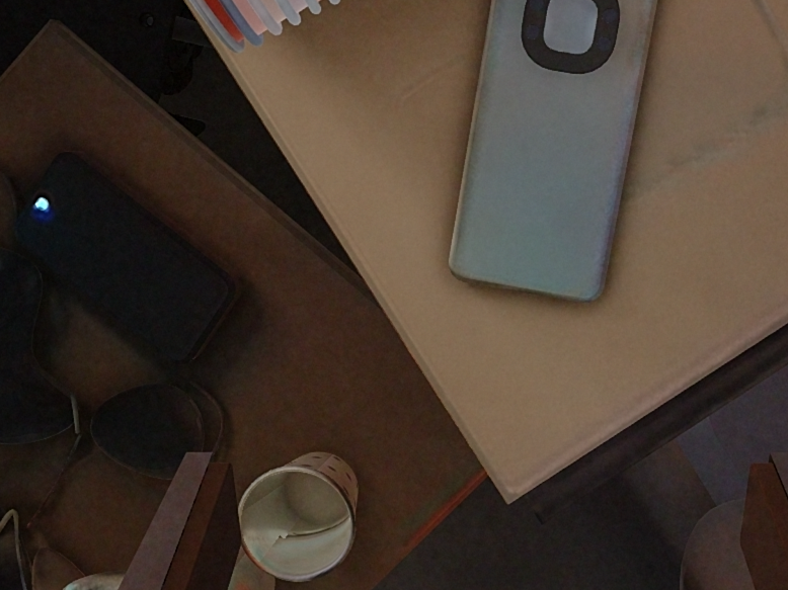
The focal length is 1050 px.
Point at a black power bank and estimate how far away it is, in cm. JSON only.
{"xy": [76, 190], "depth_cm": 68.2}
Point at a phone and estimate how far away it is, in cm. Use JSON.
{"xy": [595, 5], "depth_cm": 47.9}
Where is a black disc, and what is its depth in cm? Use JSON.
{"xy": [143, 441], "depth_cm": 70.6}
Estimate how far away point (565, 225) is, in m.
0.495
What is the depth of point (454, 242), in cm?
50.0
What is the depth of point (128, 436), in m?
0.706
